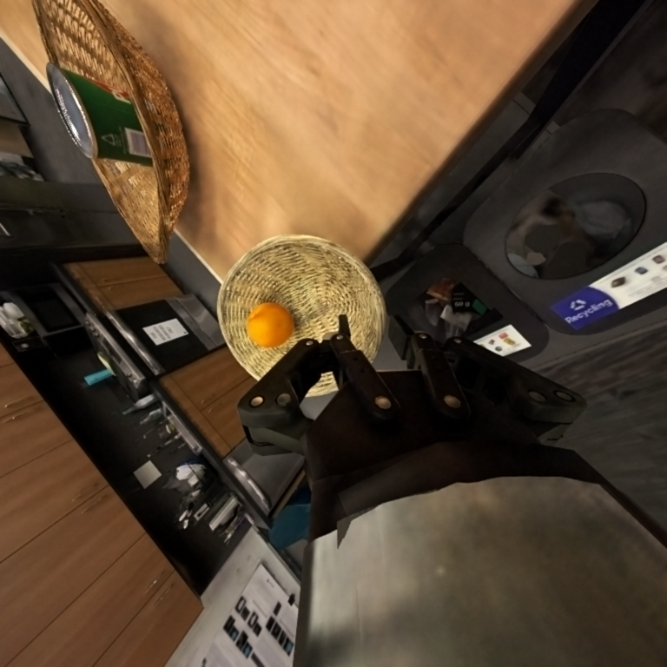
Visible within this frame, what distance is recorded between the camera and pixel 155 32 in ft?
0.67

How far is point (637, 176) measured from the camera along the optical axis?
347mm

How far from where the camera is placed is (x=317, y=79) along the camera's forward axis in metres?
0.15

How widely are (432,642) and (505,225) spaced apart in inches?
25.43

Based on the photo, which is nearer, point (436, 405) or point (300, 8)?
point (436, 405)

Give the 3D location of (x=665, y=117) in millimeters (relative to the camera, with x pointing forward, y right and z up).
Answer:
(576, 980, 637)

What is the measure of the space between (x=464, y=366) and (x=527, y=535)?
0.369ft

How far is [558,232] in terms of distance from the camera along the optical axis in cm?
58.5

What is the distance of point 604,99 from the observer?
61.1 centimetres

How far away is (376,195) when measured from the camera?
163mm

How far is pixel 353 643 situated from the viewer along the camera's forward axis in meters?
0.02

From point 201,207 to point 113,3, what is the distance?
20.1 cm

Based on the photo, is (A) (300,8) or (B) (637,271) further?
(B) (637,271)

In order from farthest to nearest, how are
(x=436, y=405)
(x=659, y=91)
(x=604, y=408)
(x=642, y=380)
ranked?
(x=604, y=408), (x=642, y=380), (x=659, y=91), (x=436, y=405)

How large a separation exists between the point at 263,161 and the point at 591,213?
941 mm

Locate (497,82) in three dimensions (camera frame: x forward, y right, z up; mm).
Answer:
(111, 93, 143)

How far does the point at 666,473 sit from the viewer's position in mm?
883
